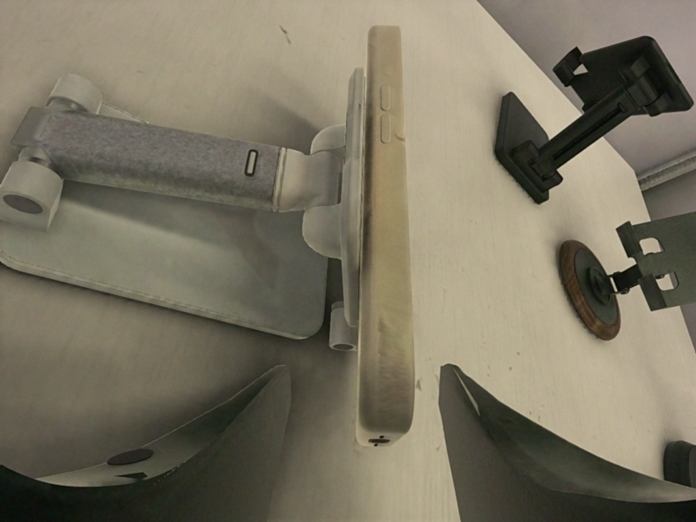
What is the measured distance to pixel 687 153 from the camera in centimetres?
69.5

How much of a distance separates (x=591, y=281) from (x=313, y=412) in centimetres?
30.3

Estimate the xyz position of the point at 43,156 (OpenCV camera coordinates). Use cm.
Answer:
(-8.1, -2.8, 10.8)

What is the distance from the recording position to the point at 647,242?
57.5cm

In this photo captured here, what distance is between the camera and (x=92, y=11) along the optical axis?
16.3 centimetres

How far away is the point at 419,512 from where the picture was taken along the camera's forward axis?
0.17 m

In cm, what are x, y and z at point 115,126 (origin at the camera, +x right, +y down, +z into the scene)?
(-6.6, -3.8, 11.6)

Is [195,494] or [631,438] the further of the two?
[631,438]

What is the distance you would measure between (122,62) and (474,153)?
256 mm

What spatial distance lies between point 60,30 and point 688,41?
70.7 cm

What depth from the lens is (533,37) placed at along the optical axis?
0.55 meters

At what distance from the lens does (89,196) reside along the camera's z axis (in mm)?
129

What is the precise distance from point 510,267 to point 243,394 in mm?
244

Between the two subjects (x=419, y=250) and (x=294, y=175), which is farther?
(x=419, y=250)

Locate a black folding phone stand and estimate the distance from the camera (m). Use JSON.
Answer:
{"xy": [624, 68], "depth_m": 0.303}

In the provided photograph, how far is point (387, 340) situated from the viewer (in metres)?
0.10

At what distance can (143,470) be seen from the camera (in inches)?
2.59

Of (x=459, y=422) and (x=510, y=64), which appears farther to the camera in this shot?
(x=510, y=64)
